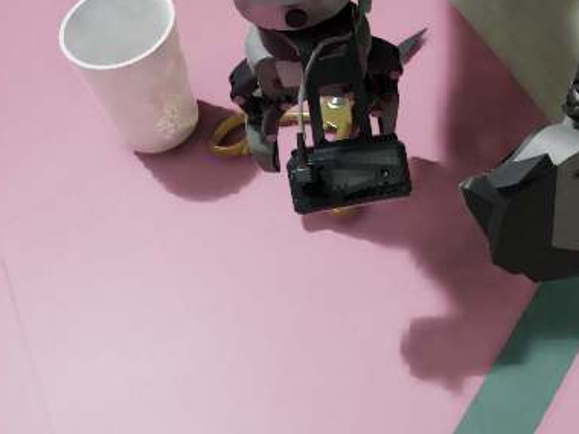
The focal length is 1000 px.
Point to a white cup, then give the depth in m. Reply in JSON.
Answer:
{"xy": [98, 37], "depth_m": 0.737}

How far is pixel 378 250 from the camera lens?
0.69 m

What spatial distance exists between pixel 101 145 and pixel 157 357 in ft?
0.64

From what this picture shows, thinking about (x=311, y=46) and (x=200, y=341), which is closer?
(x=311, y=46)

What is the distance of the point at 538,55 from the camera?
0.76 meters

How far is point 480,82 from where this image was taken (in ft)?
2.47

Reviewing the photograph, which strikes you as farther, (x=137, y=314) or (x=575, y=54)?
(x=575, y=54)

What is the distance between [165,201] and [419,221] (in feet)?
0.62

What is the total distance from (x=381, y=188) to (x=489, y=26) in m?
0.28

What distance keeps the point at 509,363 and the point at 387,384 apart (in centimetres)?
7.6

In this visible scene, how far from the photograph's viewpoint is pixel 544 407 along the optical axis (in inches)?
23.70

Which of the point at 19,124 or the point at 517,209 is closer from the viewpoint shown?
the point at 517,209

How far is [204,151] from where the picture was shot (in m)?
0.76

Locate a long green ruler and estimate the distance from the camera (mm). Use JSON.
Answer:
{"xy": [509, 425], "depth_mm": 600}

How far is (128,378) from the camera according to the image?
2.180 feet

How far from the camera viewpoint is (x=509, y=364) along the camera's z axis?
0.62 m

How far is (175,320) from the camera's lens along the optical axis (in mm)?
682

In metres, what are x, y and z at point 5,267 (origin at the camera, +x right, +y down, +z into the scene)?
(-0.207, 0.036, 0.732)

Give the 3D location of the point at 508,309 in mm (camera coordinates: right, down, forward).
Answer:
(140, 60, 644)
